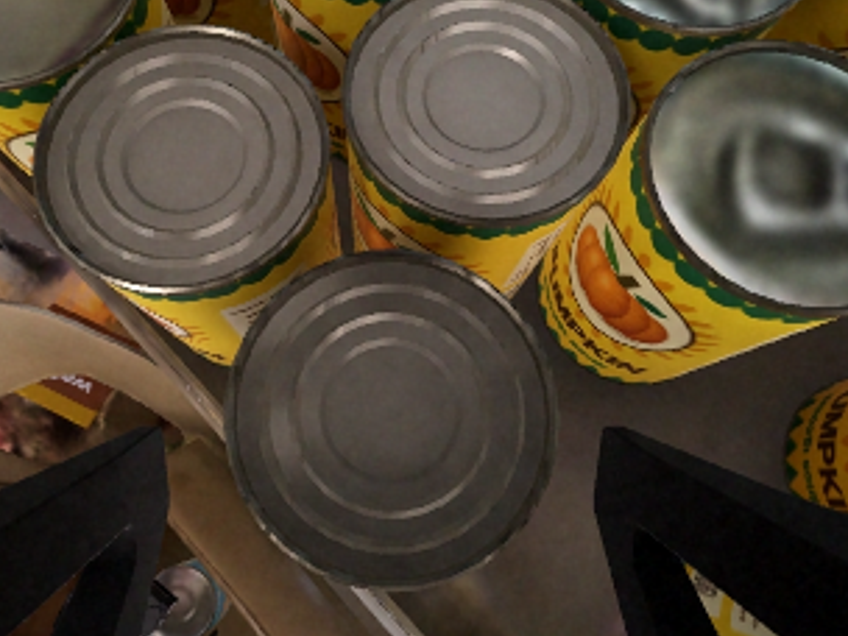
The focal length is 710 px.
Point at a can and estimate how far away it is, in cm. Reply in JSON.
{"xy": [358, 422], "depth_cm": 11.7}
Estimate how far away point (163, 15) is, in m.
0.16
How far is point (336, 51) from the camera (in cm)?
16.8
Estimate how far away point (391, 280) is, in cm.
12.4
